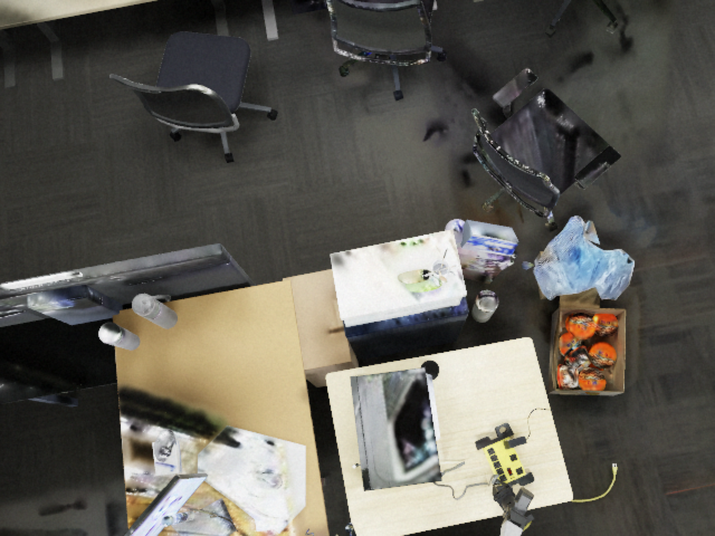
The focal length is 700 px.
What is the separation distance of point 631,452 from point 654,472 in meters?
0.144

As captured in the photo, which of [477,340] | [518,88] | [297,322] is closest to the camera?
[297,322]

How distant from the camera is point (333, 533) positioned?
12.000 feet

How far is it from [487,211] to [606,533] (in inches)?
71.50

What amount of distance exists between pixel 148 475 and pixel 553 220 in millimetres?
2481

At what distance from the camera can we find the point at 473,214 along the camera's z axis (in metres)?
4.068

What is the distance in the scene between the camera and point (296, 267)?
159.52 inches

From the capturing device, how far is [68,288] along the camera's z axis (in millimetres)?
2928

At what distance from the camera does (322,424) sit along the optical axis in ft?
12.491

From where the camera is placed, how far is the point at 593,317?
3778 millimetres

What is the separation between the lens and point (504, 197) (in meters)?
4.085

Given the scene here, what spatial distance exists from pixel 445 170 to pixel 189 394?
1.987 m

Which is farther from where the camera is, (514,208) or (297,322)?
(514,208)

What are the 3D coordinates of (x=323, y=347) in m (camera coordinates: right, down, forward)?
(-0.154, 0.361, 3.174)

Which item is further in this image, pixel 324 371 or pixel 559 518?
pixel 559 518

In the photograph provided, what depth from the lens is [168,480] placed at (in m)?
3.042

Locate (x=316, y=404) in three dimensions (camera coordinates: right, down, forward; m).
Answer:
(-0.223, 0.748, 3.838)

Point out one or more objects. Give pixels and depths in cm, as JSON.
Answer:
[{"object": "microwave", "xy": [394, 442], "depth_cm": 267.7}, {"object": "yellow power strip", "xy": [491, 449], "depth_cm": 288.1}]
